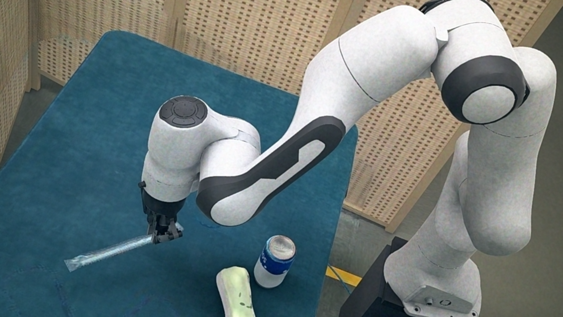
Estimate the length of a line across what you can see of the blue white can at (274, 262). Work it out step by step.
Physical span ≈ 6.3 cm
Opposite edges: (260, 255), (288, 269)
Span in pixels = √((288 - 260)² + (269 - 255)²) = 31 px
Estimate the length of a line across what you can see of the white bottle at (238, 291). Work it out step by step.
Physical span ≈ 5.9 cm
Opposite edges: (219, 294), (250, 290)
Span in pixels = √((250 - 219)² + (294 - 290)²) = 31 px
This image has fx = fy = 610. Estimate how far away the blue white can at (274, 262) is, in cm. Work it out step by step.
Depth = focal length · physical span / span in pixels = 610 · 6.3 / 31 = 124.0 cm
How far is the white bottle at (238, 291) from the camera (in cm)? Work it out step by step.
Depth = focal length · physical span / span in pixels = 610 · 5.9 / 31 = 116.1 cm
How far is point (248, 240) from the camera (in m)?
1.308
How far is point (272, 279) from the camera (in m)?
1.211
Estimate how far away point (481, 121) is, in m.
0.808
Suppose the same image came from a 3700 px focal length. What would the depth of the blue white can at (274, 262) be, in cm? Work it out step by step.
Depth = focal length · physical span / span in pixels = 3700 · 6.3 / 31 = 751.9 cm
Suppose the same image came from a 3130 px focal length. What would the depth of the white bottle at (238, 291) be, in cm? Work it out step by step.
Depth = focal length · physical span / span in pixels = 3130 · 5.9 / 31 = 595.7 cm
